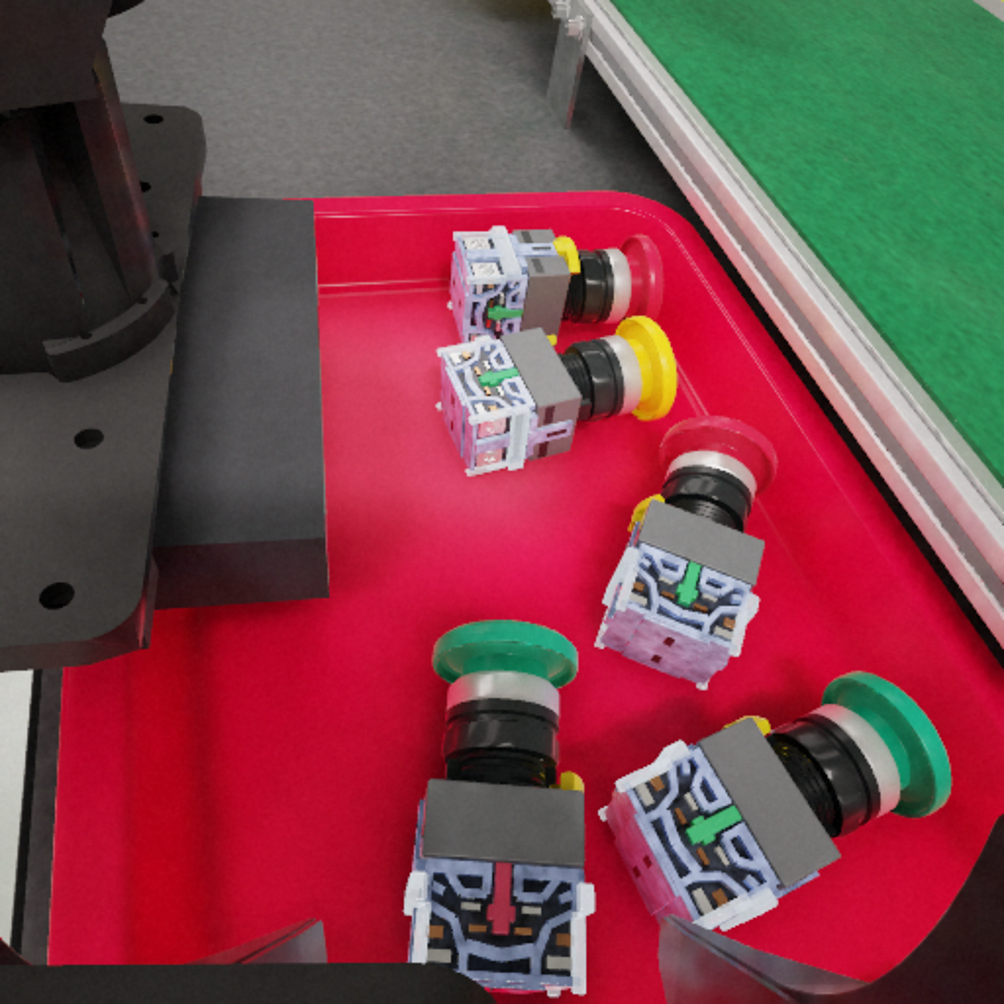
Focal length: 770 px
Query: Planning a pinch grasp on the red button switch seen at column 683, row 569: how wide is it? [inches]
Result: 1.6 in
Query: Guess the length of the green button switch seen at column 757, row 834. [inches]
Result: 3.3 in
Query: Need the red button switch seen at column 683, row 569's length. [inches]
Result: 3.3 in
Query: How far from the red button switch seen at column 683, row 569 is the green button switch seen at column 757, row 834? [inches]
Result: 2.9 in
